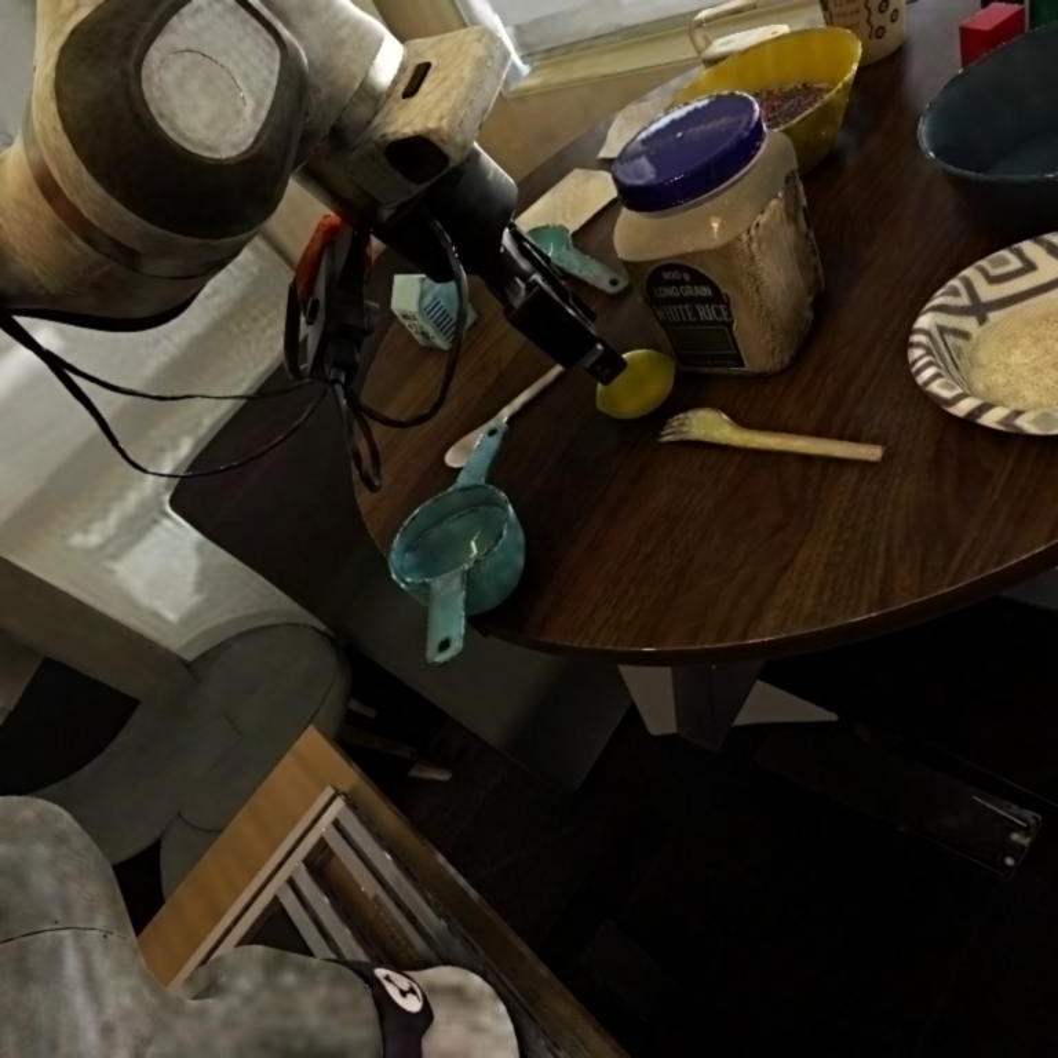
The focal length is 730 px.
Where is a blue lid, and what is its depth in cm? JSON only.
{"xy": [683, 166], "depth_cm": 41.8}
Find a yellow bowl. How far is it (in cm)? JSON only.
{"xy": [799, 48], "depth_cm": 64.8}
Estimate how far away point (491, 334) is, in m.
0.723
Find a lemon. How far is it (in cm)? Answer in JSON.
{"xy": [642, 378], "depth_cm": 51.0}
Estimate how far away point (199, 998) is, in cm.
38.9
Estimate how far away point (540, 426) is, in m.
0.597
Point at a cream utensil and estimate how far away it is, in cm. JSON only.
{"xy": [710, 431], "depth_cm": 48.2}
